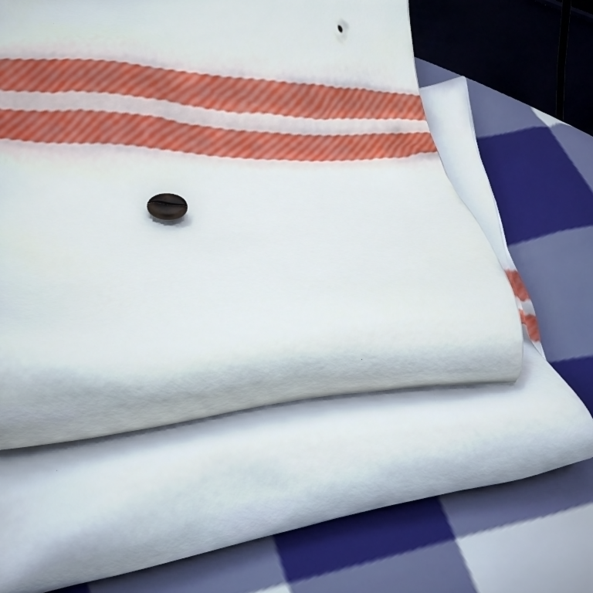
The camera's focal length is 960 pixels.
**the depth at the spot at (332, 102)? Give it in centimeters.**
~27.3 cm

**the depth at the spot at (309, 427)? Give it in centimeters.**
~22.0 cm

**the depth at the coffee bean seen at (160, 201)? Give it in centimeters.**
~23.7 cm

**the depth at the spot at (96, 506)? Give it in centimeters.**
~20.4 cm

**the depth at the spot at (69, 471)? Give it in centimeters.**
~20.9 cm

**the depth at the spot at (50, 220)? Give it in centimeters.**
~23.4 cm

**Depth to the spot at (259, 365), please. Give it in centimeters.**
~20.7 cm

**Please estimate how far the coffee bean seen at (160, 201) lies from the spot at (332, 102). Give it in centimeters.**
~6.5 cm

